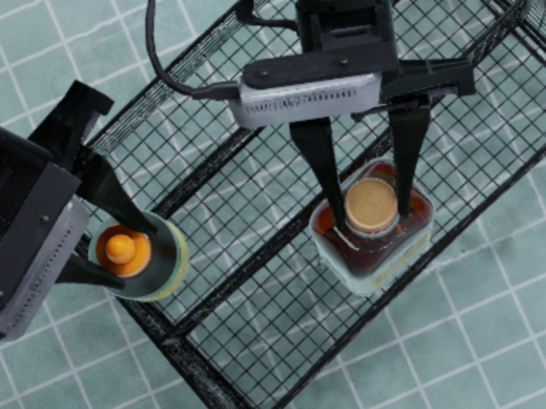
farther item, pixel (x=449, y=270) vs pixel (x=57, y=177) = pixel (x=449, y=270)
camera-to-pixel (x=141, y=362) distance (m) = 1.57
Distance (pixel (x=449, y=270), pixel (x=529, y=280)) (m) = 0.06
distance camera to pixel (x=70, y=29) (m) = 1.60
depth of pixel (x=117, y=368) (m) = 1.57
